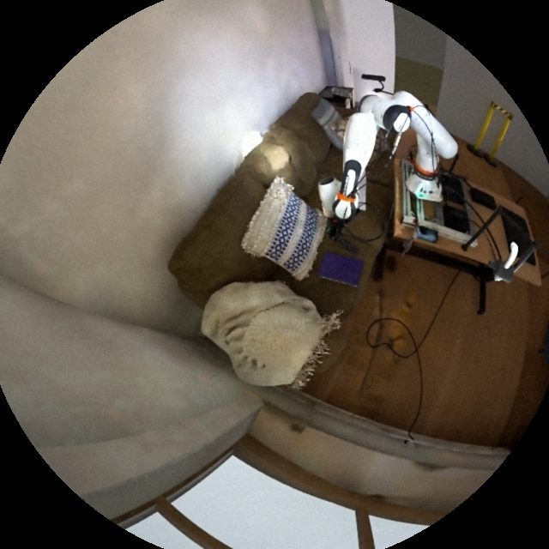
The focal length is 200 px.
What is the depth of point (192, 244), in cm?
89.5
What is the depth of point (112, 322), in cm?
74.7
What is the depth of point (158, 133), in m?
0.671
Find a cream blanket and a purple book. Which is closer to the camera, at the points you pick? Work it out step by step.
Cream blanket: at (270, 320), depth ≈ 82.4 cm
Purple book: at (351, 273), depth ≈ 104.8 cm
Depths: 82.4 < 104.8
Closer to the camera: cream blanket
